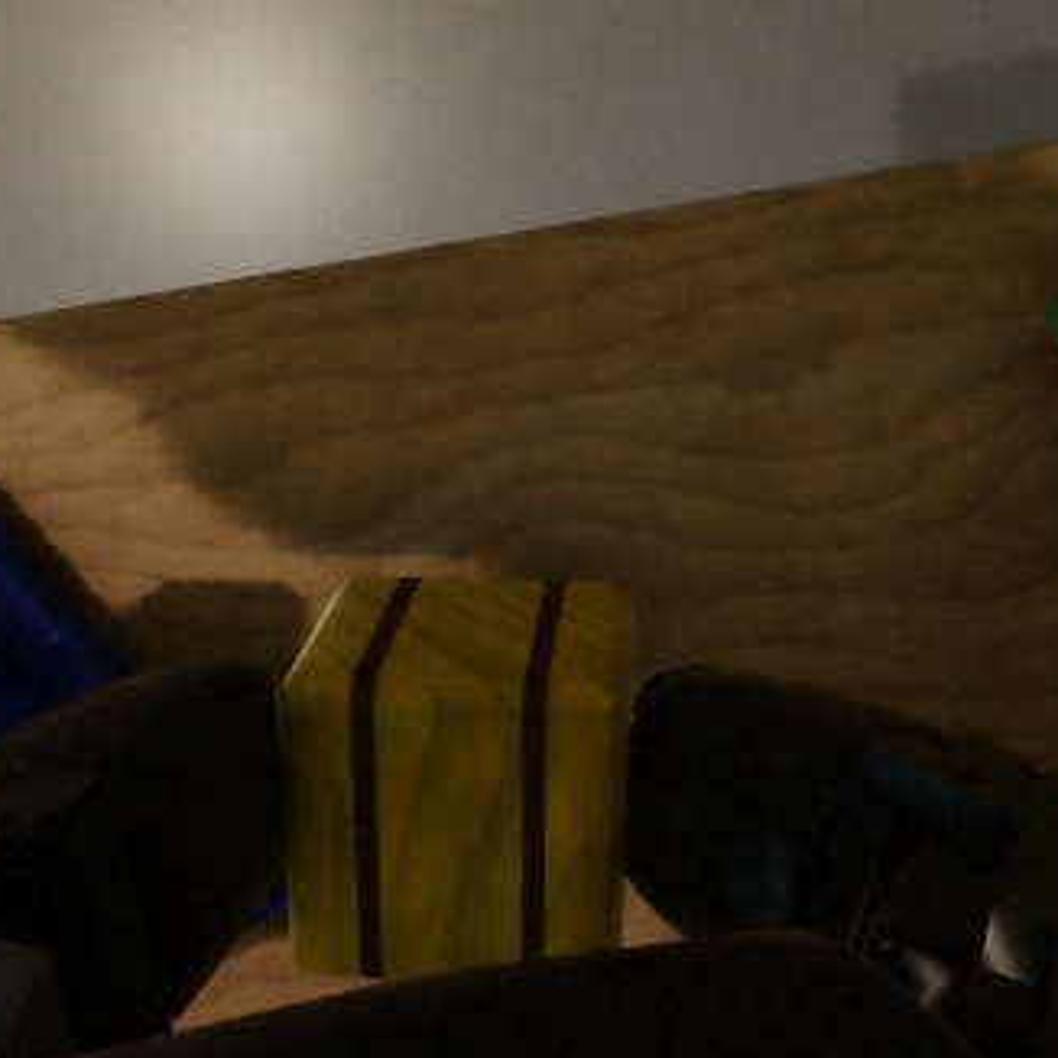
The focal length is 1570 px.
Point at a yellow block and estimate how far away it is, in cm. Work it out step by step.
Location: (517, 748)
Edge pixels: (283, 777), (626, 777)
Apparent size = 626 − 283 = 343 px
Actual size ≈ 2.8 cm
Distance from the camera = focal length × actual size ÷ apparent size = 1570 × 2.8 ÷ 343 = 12.8 cm
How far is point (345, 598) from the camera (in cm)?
14.6
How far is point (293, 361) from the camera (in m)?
0.180
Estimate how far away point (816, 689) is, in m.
0.129
